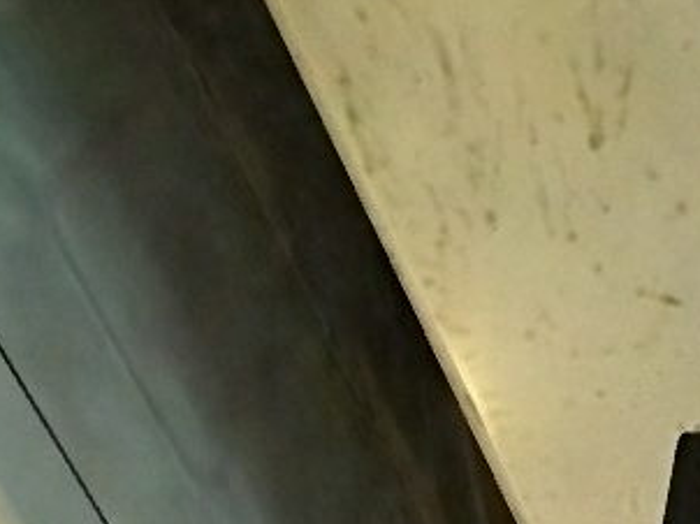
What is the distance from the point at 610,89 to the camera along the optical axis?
0.270m

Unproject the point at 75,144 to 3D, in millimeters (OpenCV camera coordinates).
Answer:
(-97, -41, 353)

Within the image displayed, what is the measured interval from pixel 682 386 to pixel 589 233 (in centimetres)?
5.6

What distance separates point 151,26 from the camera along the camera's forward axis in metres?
0.533

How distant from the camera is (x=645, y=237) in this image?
0.930 ft

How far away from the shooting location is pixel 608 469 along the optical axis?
307 mm

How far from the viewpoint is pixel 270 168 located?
0.704 meters

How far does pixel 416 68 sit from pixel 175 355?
153 mm

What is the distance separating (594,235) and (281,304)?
29.7cm

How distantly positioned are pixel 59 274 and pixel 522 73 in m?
0.144

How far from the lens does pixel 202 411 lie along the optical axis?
1.213 ft

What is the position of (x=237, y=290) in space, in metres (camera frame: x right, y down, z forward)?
(-0.054, 0.014, 0.486)

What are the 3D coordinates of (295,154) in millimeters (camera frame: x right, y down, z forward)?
(-46, -90, 844)

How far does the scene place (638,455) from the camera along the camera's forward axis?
30.6cm

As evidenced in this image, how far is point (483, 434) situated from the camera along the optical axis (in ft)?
0.997

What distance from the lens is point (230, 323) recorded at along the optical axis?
45.2 centimetres
